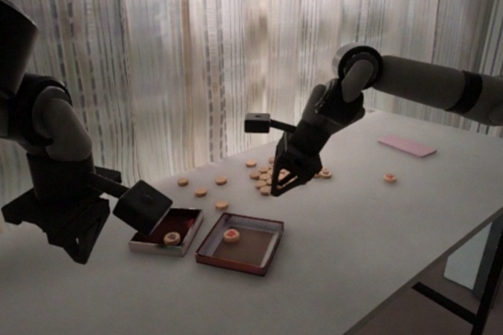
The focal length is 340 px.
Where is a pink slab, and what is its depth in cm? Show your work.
Position in the image: (394, 143)
Endpoints: (382, 137), (431, 154)
Size in pixels = sqrt((431 - 382)^2 + (154 - 137)^2) = 52 px
Physical size: about 13.6 cm
Depth = focal length * physical size / size in pixels = 340 * 13.6 / 52 = 88.9 cm
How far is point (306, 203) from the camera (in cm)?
67.9
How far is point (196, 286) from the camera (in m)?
0.50
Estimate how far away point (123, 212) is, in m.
0.32
